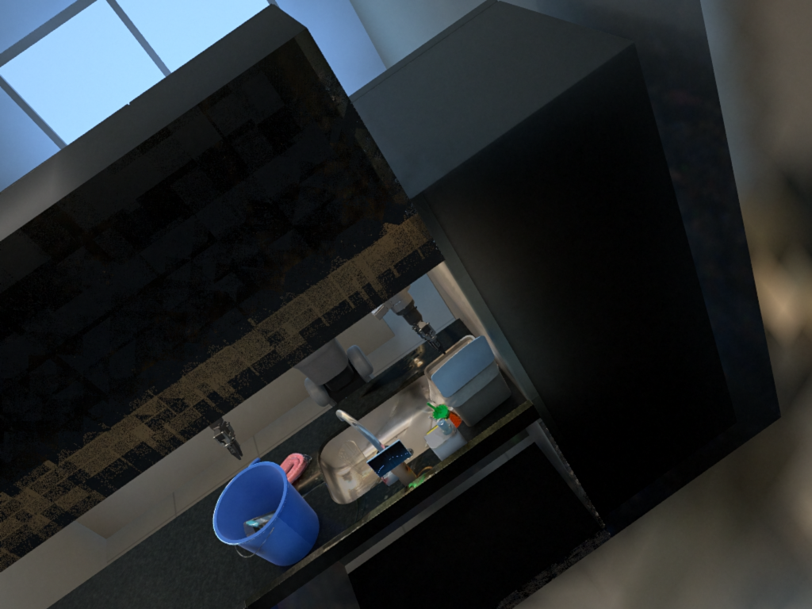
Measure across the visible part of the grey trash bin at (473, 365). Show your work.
Real size ≈ 21.3 cm
Edge pixels: (433, 385), (488, 342)
Apparent size = √((488 - 433)² + (385 - 342)²) = 70 px
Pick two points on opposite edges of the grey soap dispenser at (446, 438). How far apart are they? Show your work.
Real size ≈ 10.2 cm
Edge pixels: (432, 450), (458, 430)
Apparent size = √((458 - 432)² + (450 - 430)²) = 33 px
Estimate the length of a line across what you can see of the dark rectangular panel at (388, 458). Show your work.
Real size ≈ 11.8 cm
Edge pixels: (373, 470), (405, 447)
Apparent size = √((405 - 373)² + (470 - 447)²) = 39 px
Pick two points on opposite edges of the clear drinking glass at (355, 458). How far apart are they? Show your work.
Real size ≈ 15.0 cm
Edge pixels: (341, 444), (369, 472)
Apparent size = √((369 - 341)² + (472 - 444)²) = 40 px
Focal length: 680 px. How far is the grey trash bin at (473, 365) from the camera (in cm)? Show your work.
Depth = focal length · real size / apparent size = 680 · 21.3 / 70 = 206.9 cm
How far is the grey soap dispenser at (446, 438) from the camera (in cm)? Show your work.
Depth = focal length · real size / apparent size = 680 · 10.2 / 33 = 210.2 cm
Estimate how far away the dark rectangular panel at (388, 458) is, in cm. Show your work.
Depth = focal length · real size / apparent size = 680 · 11.8 / 39 = 205.7 cm
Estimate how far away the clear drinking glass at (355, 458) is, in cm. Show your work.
Depth = focal length · real size / apparent size = 680 · 15.0 / 40 = 255.0 cm
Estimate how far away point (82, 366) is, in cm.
151.4
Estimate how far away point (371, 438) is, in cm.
209.1
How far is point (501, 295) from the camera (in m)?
1.97
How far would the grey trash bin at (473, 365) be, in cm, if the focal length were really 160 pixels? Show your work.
Depth = focal length · real size / apparent size = 160 · 21.3 / 70 = 48.7 cm
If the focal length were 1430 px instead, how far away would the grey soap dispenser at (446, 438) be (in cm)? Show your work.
Depth = focal length · real size / apparent size = 1430 · 10.2 / 33 = 442.0 cm
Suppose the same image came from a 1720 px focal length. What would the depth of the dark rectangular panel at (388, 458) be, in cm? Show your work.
Depth = focal length · real size / apparent size = 1720 · 11.8 / 39 = 520.4 cm
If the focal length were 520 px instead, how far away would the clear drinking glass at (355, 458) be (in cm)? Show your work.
Depth = focal length · real size / apparent size = 520 · 15.0 / 40 = 195.0 cm
